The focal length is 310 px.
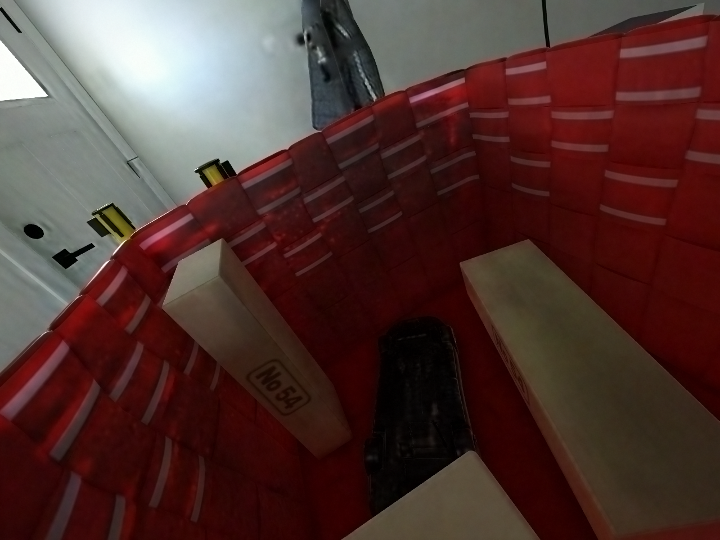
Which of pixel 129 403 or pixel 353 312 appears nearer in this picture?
pixel 129 403

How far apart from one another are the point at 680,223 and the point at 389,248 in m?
0.085

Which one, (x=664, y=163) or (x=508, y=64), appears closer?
(x=664, y=163)

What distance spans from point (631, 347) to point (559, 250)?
0.050 metres

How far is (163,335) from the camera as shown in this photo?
0.081m

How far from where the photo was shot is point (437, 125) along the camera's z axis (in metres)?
0.117

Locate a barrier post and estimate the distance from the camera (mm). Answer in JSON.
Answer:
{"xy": [104, 219], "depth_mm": 965}

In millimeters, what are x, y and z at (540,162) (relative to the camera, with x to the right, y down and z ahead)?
(57, -34, 97)

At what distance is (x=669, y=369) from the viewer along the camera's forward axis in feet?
0.284

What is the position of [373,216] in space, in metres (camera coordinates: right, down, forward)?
(0.005, -0.021, 0.121)

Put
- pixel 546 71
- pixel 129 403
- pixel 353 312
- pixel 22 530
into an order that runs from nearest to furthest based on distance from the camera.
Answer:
pixel 22 530
pixel 129 403
pixel 546 71
pixel 353 312

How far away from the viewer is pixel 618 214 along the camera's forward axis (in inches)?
3.18

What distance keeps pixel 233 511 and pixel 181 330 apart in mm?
48

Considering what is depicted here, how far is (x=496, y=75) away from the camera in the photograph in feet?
0.328

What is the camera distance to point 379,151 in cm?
11.4

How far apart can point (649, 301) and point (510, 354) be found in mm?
47

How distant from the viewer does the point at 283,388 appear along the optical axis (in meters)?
0.085

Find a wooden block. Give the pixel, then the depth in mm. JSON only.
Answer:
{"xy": [639, 490], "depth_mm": 48}

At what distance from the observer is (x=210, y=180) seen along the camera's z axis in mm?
784
